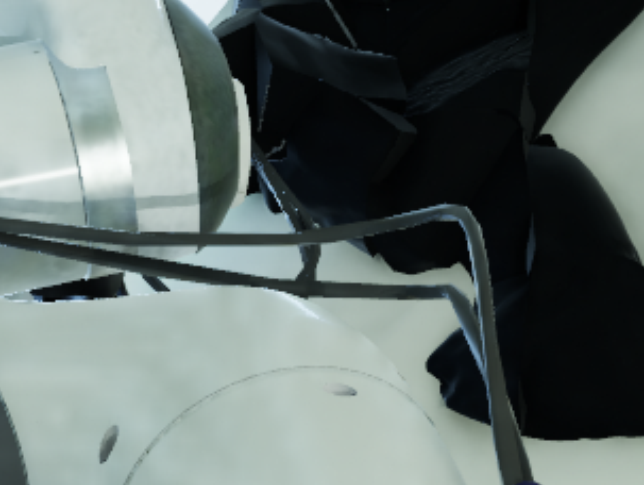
### How far from pixel x=62, y=322 is pixel x=566, y=184 (inches)?
20.5 in

### Depth comparison between pixel x=313, y=462 and pixel x=120, y=292: which is farther?
pixel x=120, y=292

### depth from camera for pixel x=566, y=184
Measure in inches.
50.5 in

### I want to know how far pixel x=196, y=75 is from pixel x=621, y=177. Measure in inches.
15.7 in

### What is the distance between the camera and pixel x=326, y=67 (inches)?
50.9 in

### depth of pixel x=62, y=322
Measure in inches.
31.9 in

### How much farther away does pixel x=621, y=177 sit than pixel x=196, y=75 (inches)?
13.5 in

